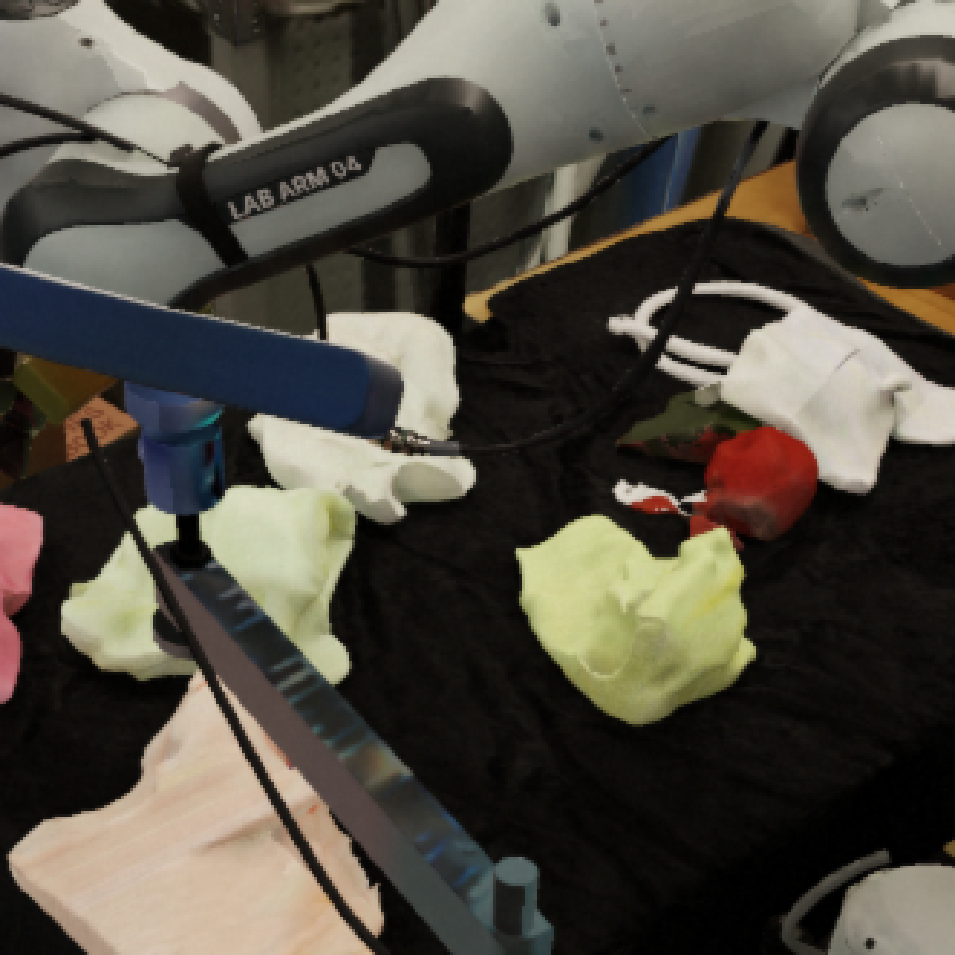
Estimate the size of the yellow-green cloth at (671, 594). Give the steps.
Physical size ≈ 14.2 cm
Edge pixels: (548, 653), (740, 562)
Size in pixels = √((740 - 548)² + (653 - 562)²) = 212 px
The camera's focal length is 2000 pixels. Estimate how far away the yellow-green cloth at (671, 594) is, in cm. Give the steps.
Distance = focal length · physical size / size in pixels = 2000 · 14.2 / 212 = 134.0 cm
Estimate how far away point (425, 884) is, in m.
0.675
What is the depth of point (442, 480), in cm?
146.7
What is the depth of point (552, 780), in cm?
125.9
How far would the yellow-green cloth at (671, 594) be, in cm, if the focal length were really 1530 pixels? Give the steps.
Distance = focal length · physical size / size in pixels = 1530 · 14.2 / 212 = 102.5 cm
